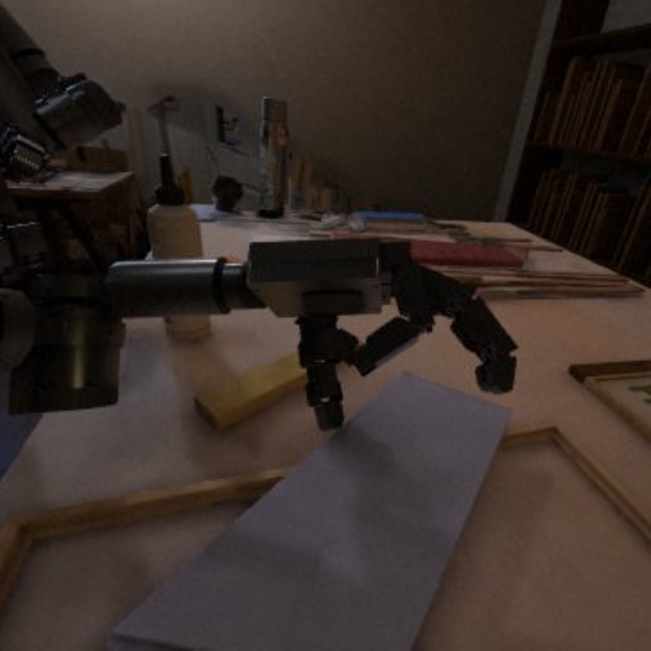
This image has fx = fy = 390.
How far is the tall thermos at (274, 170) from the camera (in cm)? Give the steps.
True size ≈ 24.8 cm
Edges: (274, 127), (274, 218)
Size in the image = 218 - 127 = 91 px
Depth = focal length × true size / size in the image = 390 × 24.8 / 91 = 106.3 cm
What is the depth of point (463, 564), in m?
0.31
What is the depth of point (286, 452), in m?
0.40
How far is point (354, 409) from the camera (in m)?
0.46
